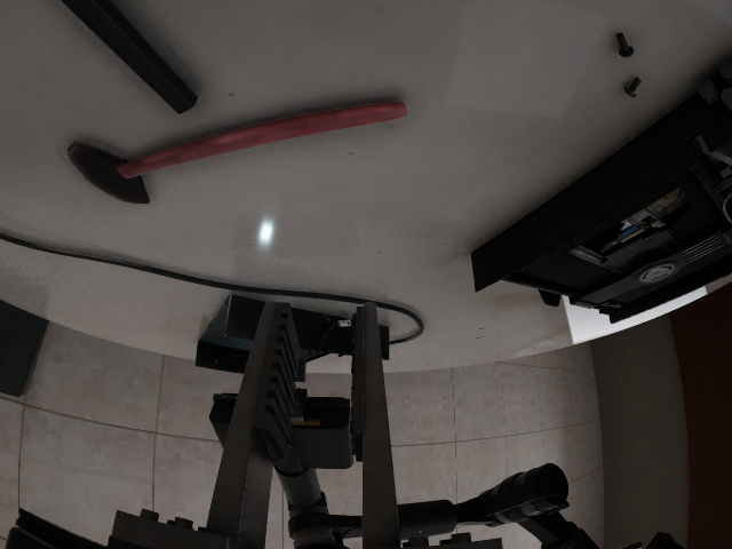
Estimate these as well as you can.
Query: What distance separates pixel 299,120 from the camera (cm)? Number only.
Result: 13.5
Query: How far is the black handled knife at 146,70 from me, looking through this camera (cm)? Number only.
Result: 10.3
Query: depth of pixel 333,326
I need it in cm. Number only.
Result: 36.7
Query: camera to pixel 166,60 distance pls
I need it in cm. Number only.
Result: 10.8
